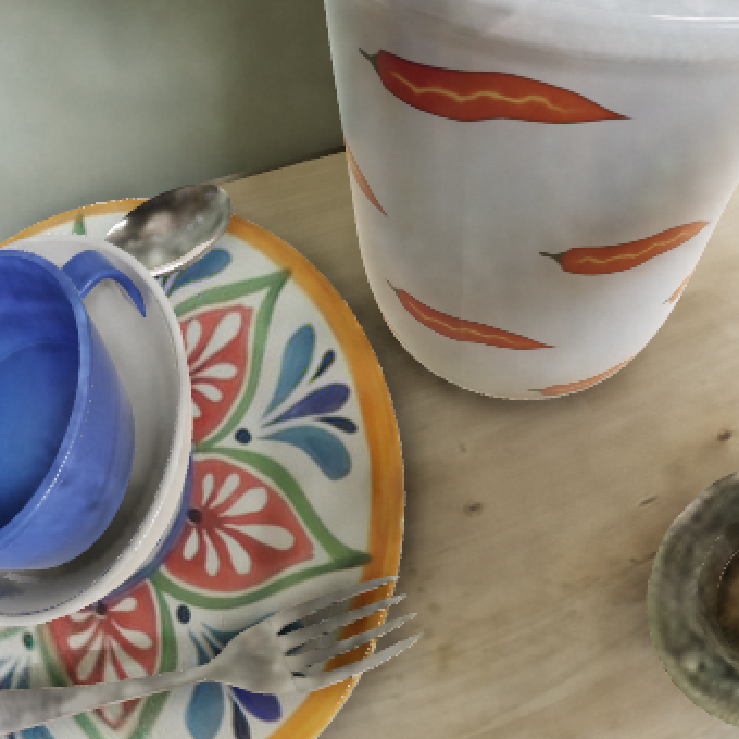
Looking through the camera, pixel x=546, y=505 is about 22.1 cm away.
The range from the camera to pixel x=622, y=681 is 18.8 cm.
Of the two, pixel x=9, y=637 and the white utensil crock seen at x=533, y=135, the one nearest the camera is the white utensil crock seen at x=533, y=135.
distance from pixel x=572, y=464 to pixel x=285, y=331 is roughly 12.4 cm
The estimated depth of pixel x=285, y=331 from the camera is 24.9 cm.
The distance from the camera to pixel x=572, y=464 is 22.6 cm.
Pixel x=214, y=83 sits 26.3 cm from the camera.
